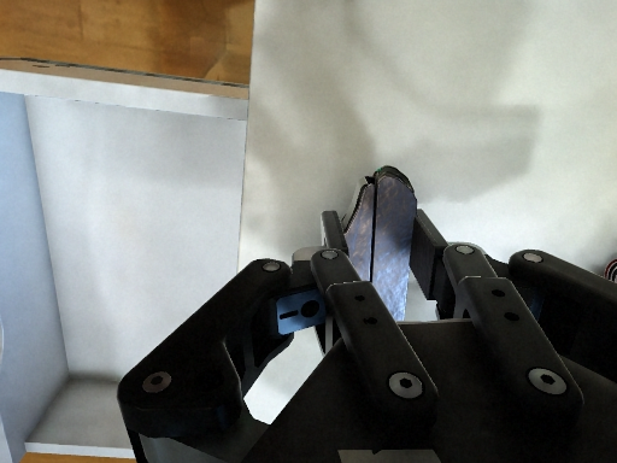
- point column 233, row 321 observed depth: 0.095 meters
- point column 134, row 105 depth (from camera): 0.230 meters
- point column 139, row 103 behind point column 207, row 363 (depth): 0.148 meters
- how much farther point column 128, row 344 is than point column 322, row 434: 0.323 meters
